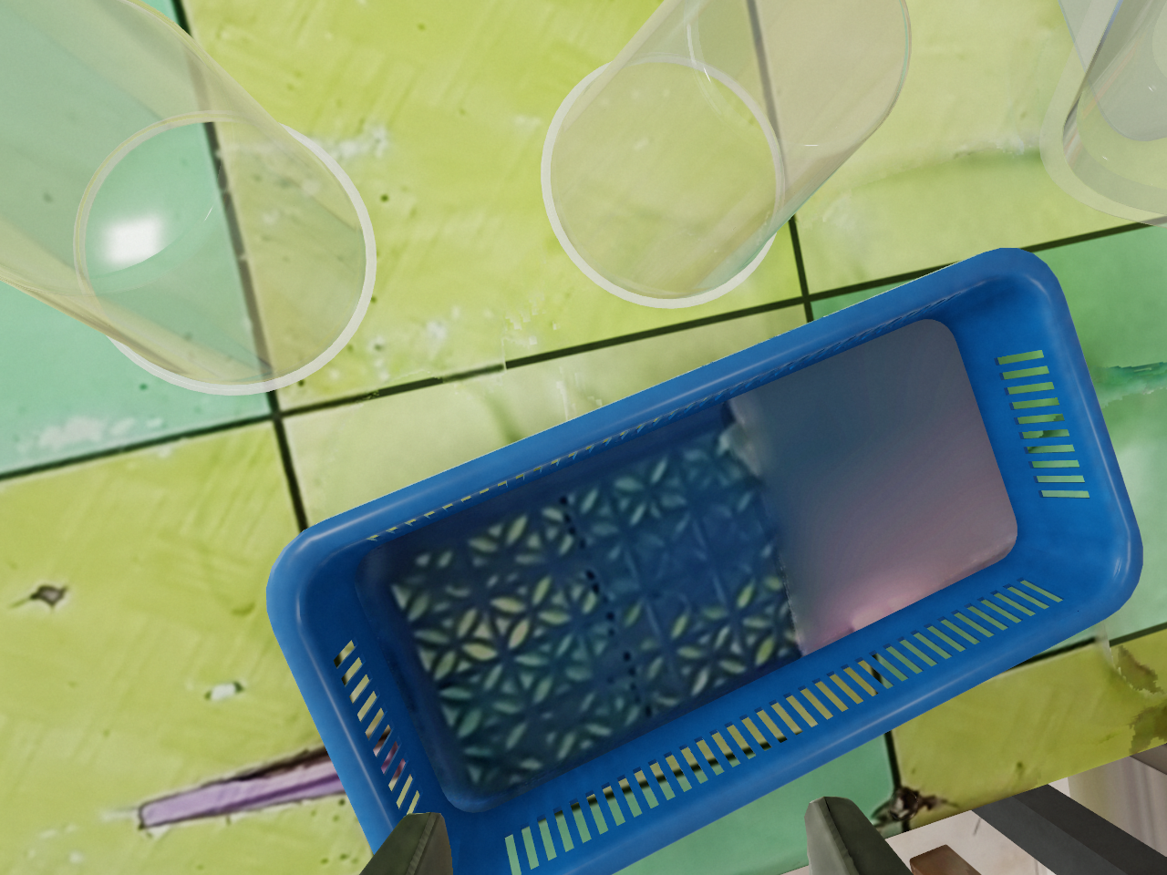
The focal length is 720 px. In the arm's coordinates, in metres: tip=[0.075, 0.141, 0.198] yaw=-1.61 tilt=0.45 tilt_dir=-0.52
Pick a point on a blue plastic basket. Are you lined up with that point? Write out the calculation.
Blue plastic basket: pixel (923, 478)
Going straight down, the gripper lands at: (505, 545)
Error right in the picture ≈ 0.192 m
Error up in the picture ≈ 0.017 m
Picture right, in the arm's axes = (cos(yaw), sin(yaw)) = (cos(-1.61), sin(-1.61)) = (-0.039, -0.999)
Picture up, in the arm's axes = (-sin(yaw), cos(yaw)) = (0.999, -0.039)
Move = error right · picture right + error up · picture up = 0.192 · (-0.039, -0.999) + 0.017 · (0.999, -0.039) = (0.009, -0.192) m
Target = tip + move = (0.075, 0.141) + (0.009, -0.192) = (0.084, -0.051) m
Length of the move = √(0.009² + (-0.192)²) = 0.192 m
Lined up (within 0.02 m)? 0.192 ≥ 0.02, so no
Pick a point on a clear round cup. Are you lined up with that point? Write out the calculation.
Clear round cup: pixel (714, 191)
Going straight down, the gripper lands at: (505, 545)
Error right in the picture ≈ 0.060 m
Error up in the picture ≈ 0.117 m
Picture right, in the arm's axes = (cos(yaw), sin(yaw)) = (cos(-1.61), sin(-1.61)) = (-0.039, -0.999)
Picture up, in the arm's axes = (-sin(yaw), cos(yaw)) = (0.999, -0.039)
Move = error right · picture right + error up · picture up = 0.060 · (-0.039, -0.999) + 0.117 · (0.999, -0.039) = (0.115, -0.065) m
Target = tip + move = (0.075, 0.141) + (0.115, -0.065) = (0.190, 0.076) m
Length of the move = √(0.115² + (-0.065)²) = 0.132 m
Lined up (within 0.02 m)? 0.132 ≥ 0.02, so no
